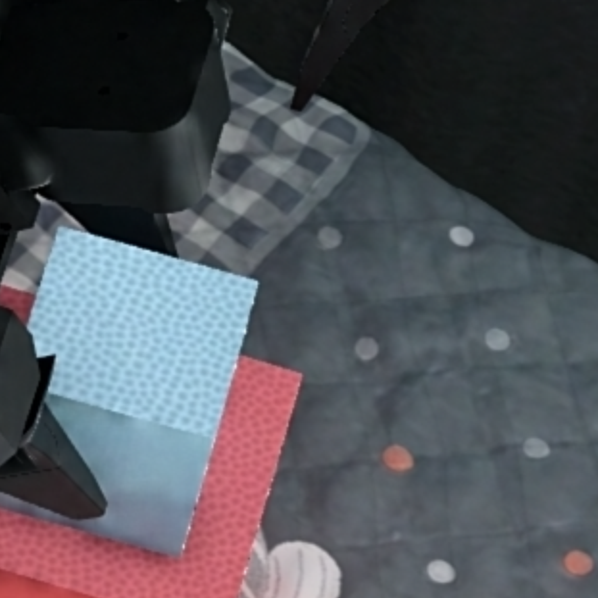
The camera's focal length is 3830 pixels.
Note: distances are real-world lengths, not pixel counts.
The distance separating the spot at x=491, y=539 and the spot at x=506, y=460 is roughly 3 cm.
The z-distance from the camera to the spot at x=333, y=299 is 131 cm.
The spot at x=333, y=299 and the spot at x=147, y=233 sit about 20 cm from each other.
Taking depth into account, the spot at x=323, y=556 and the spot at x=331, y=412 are 6 cm apart.
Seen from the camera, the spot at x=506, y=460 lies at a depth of 128 cm.
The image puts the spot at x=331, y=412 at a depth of 128 cm.
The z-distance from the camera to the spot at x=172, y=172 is 99 cm.
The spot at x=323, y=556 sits 124 cm from the camera.
